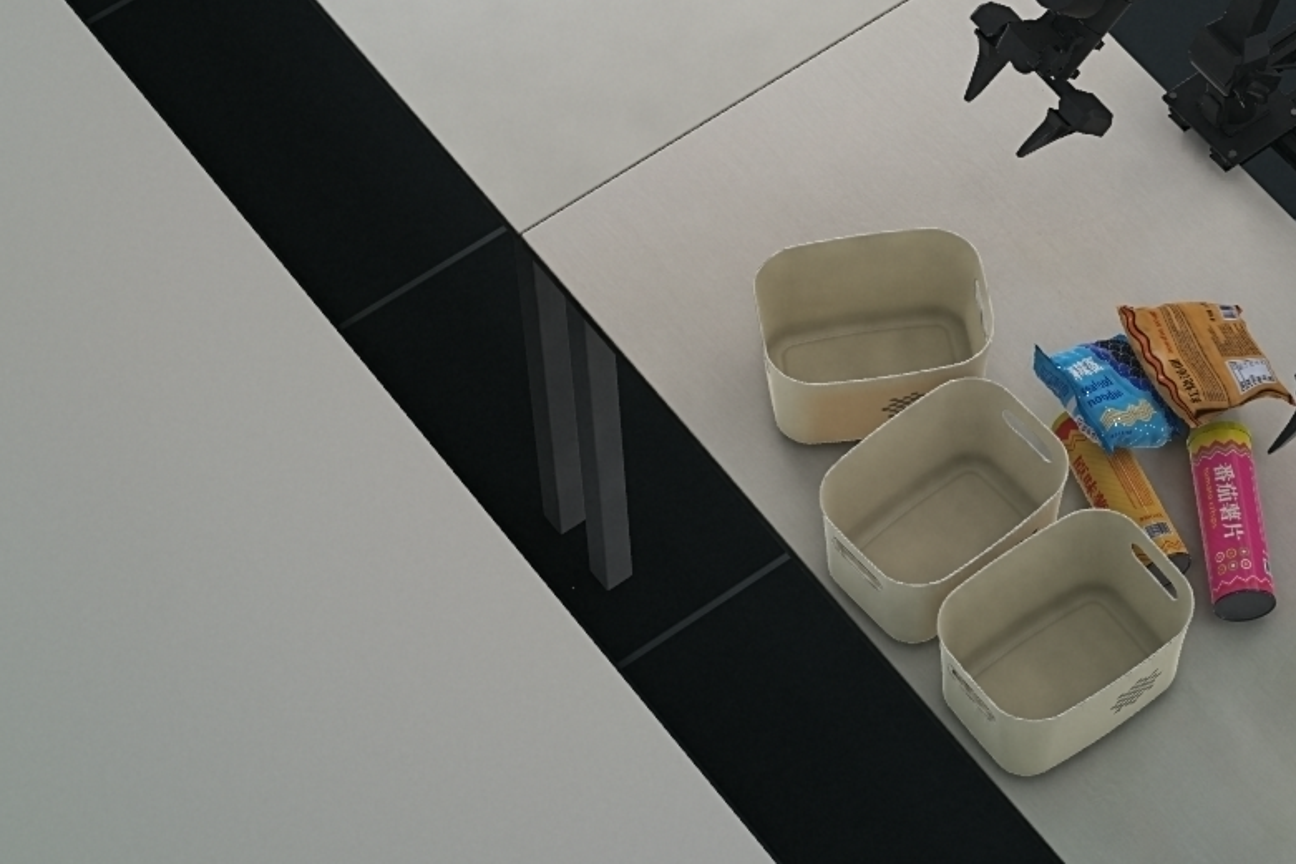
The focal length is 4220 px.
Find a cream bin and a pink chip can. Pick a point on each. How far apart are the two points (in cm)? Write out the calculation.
Cream bin: pixel (1109, 609), depth ≈ 448.4 cm
Pink chip can: pixel (1223, 451), depth ≈ 451.7 cm
Offset in the image plane ≈ 20.7 cm
Depth offset = 451.7 − 448.4 = 3.3 cm
Total distance = √(offset in the image plane² + depth offset²) = √(20.7² + 3.3²) = 21.0 cm
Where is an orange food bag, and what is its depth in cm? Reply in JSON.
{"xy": [1200, 362], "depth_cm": 453.8}
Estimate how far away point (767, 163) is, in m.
4.81
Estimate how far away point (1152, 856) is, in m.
4.32
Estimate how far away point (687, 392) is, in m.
4.64
